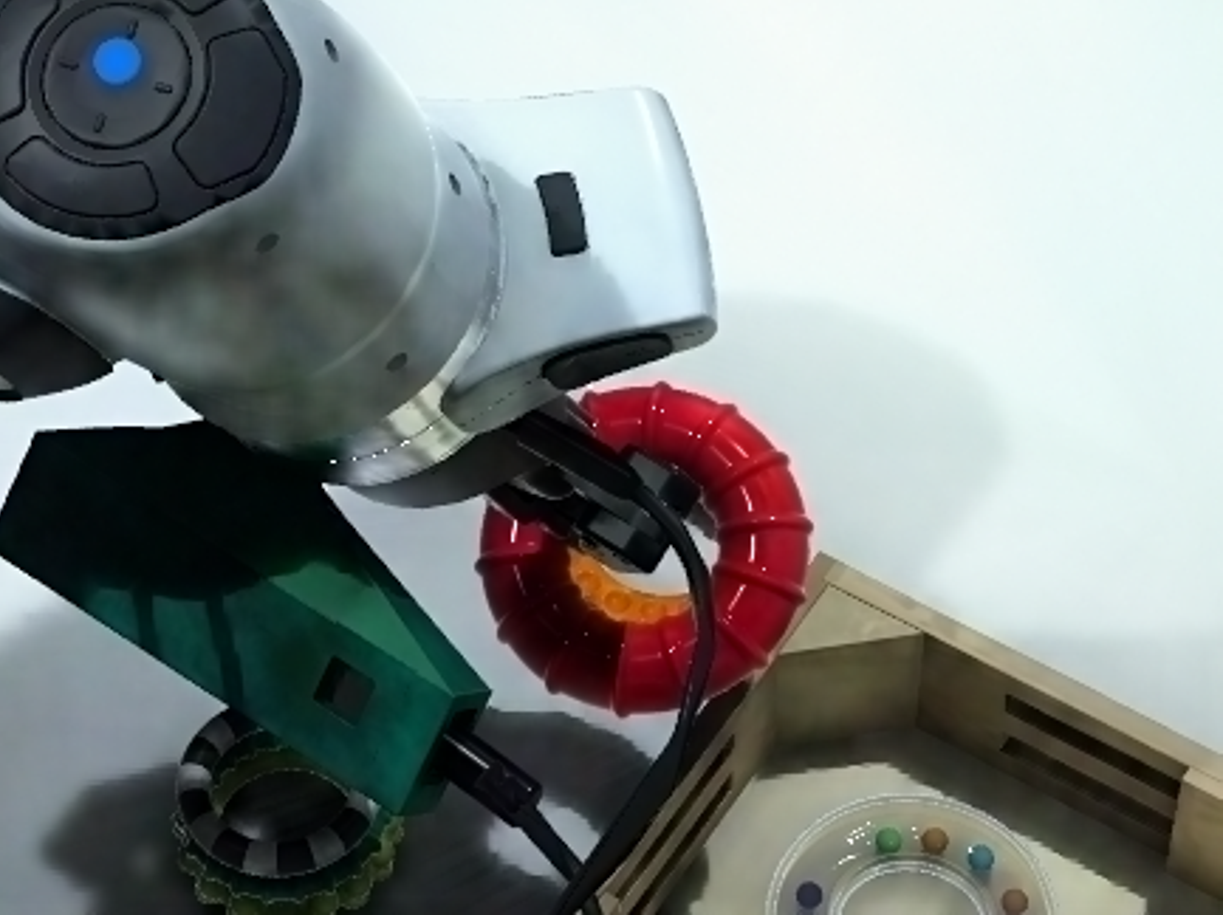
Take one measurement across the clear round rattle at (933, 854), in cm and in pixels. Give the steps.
Real size ≈ 7.1 cm
Endpoints: (785, 854), (1033, 854)
Apparent size = 1033 - 785 = 248 px
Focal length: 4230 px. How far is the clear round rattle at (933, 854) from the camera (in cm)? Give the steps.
Depth = focal length · real size / apparent size = 4230 · 7.1 / 248 = 121.1 cm
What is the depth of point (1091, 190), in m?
1.406
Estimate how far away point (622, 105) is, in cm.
101.4
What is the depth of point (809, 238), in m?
1.400
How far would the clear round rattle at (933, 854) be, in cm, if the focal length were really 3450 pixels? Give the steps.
Depth = focal length · real size / apparent size = 3450 · 7.1 / 248 = 98.8 cm
